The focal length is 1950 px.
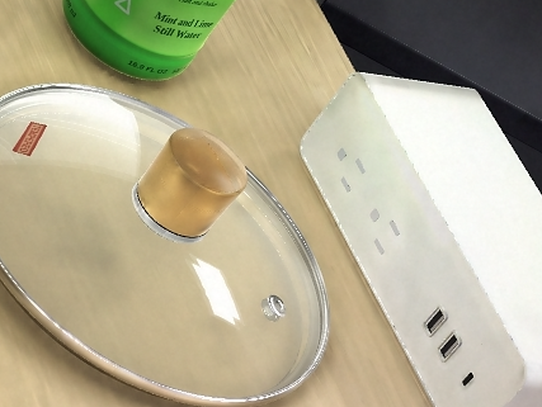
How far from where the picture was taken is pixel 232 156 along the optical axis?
773 millimetres

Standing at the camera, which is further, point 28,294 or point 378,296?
point 378,296

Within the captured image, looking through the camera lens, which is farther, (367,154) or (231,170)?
(367,154)

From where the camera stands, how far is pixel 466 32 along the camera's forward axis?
45.47 inches

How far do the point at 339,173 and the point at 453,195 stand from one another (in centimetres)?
6.3

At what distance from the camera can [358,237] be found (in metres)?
0.876

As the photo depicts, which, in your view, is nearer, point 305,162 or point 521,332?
point 521,332

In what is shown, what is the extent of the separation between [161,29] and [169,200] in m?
0.126

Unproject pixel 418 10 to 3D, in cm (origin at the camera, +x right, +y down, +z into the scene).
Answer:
(8.6, -11.3, 114.0)

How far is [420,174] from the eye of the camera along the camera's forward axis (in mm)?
848

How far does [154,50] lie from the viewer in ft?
2.837

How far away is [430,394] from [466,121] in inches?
5.50

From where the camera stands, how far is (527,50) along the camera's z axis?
1183mm

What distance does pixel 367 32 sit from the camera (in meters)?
1.097

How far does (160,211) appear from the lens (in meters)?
0.762

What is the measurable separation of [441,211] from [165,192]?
0.138m

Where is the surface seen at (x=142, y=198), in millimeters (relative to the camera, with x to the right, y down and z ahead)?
(-50, -2, 767)
